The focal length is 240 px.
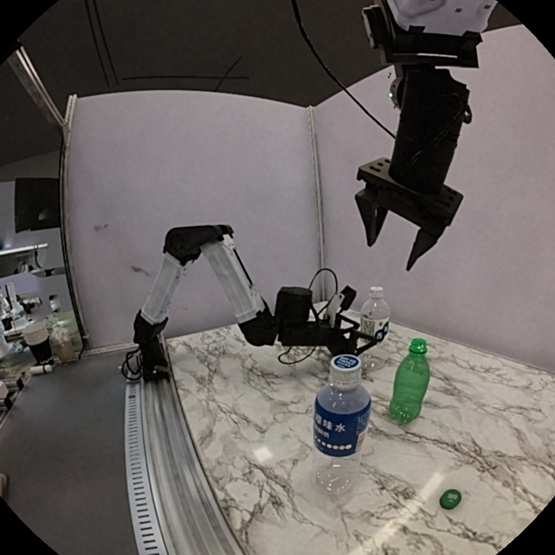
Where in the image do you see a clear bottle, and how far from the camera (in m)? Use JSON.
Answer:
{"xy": [337, 456], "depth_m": 0.207}

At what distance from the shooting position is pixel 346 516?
0.625 ft

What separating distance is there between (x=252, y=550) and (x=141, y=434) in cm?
30.3

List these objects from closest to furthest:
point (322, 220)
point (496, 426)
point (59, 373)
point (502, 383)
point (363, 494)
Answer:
point (363, 494) → point (496, 426) → point (502, 383) → point (59, 373) → point (322, 220)

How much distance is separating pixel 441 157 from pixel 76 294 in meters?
0.954

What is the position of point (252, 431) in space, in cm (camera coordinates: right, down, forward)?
(-4.4, 27.2, 37.0)

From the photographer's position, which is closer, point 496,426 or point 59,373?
point 496,426

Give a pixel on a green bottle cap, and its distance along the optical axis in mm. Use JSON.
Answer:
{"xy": [445, 494], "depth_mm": 169}

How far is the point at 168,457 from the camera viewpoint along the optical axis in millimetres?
299

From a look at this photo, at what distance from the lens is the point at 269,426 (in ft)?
1.248

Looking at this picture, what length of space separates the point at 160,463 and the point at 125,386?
0.930ft

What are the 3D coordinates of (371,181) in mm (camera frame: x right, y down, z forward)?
(91, -94, 212)

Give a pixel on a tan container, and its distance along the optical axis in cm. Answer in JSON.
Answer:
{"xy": [62, 340], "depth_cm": 55.7}

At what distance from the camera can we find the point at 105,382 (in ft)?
1.618

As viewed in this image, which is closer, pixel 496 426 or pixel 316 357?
pixel 496 426

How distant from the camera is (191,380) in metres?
0.532

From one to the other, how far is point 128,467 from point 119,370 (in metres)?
0.365

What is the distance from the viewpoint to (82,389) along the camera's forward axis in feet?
1.467

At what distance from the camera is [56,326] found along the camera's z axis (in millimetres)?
731

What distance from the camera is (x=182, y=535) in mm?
163
